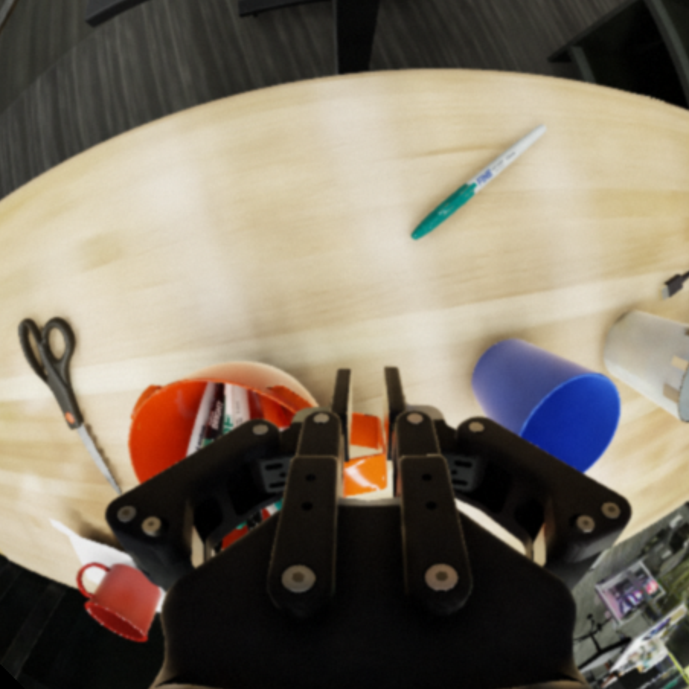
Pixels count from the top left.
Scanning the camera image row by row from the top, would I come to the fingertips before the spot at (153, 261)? No.
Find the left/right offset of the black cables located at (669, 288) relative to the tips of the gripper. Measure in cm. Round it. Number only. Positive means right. 29
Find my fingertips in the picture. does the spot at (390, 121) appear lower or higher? Higher.
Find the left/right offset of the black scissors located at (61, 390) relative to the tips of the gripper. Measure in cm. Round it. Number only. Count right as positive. -28
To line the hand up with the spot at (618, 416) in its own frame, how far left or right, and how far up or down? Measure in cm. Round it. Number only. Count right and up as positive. 15, -3
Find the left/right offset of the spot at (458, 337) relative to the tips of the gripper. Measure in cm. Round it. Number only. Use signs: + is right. 7
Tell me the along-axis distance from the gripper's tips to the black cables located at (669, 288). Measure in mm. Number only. 109
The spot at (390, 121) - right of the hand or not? Yes.
